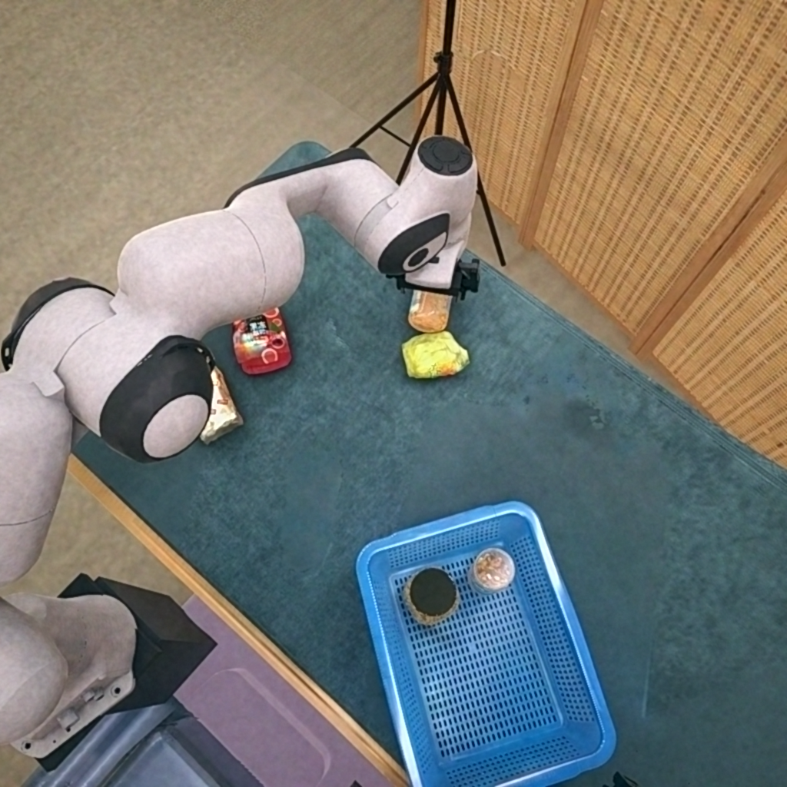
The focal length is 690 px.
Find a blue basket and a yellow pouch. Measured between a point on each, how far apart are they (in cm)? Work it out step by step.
Blue basket: pixel (583, 733), depth ≈ 92.4 cm
Yellow pouch: pixel (433, 359), depth ≈ 113.2 cm
Difference in the image plane ≈ 54.6 cm
Depth difference = 113.2 - 92.4 = 20.8 cm
Straight-line distance = √(difference in the image plane² + depth difference²) = √(54.6² + 20.8²) = 58.4 cm
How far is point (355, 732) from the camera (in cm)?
98.0
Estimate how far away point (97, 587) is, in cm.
103.4
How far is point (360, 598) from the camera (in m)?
1.040
